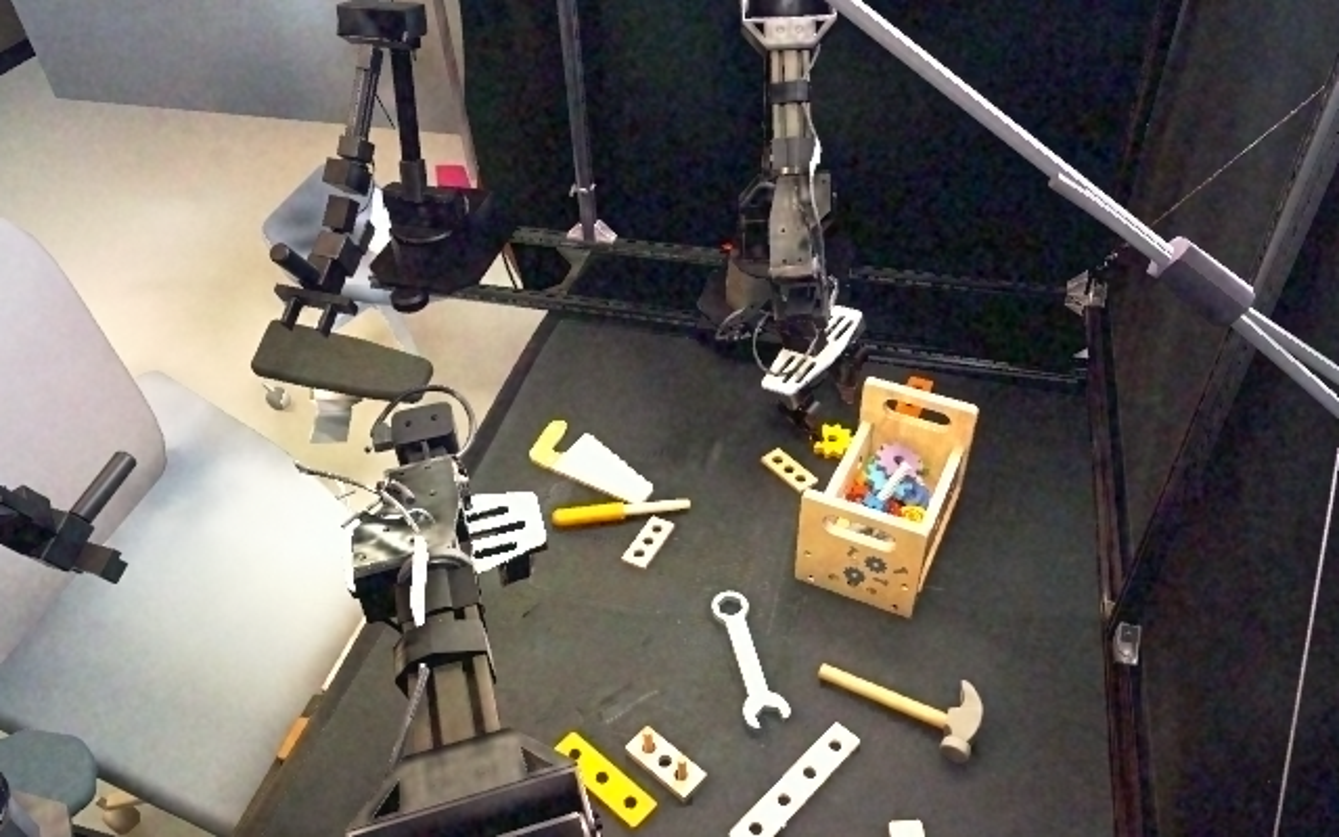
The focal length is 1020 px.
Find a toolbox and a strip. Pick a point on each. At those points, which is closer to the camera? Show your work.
Toolbox: pixel (829, 551), depth ≈ 104.9 cm
Strip: pixel (614, 800), depth ≈ 91.5 cm
Compare the depths: 91.5 < 104.9
Closer: strip
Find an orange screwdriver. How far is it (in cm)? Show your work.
Position in the image: (614, 509)
Opposite edges: (552, 518), (690, 503)
Apparent span = √((690 - 552)² + (518 - 503)²) = 139 px
True span ≈ 15.8 cm
Distance from the camera = focal length × true span / apparent span = 1020 × 15.8 / 139 = 115.9 cm
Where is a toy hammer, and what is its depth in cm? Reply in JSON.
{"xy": [959, 743], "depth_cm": 92.0}
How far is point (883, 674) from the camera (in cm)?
100.8
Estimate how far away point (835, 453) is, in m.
1.23
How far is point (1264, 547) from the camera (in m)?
0.71
